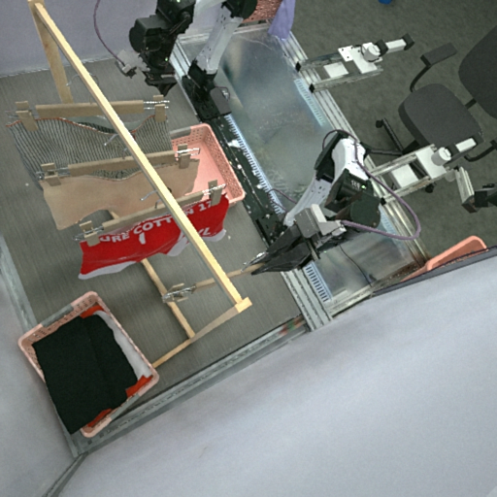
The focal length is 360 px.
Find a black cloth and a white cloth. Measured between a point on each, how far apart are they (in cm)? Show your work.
Black cloth: at (95, 374), depth ≈ 88.7 cm
White cloth: at (124, 345), depth ≈ 94.2 cm
Difference in the image plane ≈ 7.8 cm
Depth difference = 94.2 - 88.7 = 5.5 cm
Total distance = sqrt(difference in the image plane^2 + depth difference^2) = sqrt(7.8^2 + 5.5^2) = 9.5 cm
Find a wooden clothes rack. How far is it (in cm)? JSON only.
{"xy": [45, 21], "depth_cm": 58.1}
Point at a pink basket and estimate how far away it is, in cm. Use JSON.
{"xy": [106, 419], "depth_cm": 86.2}
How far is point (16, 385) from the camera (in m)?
0.74
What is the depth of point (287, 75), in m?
1.50
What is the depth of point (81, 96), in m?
1.22
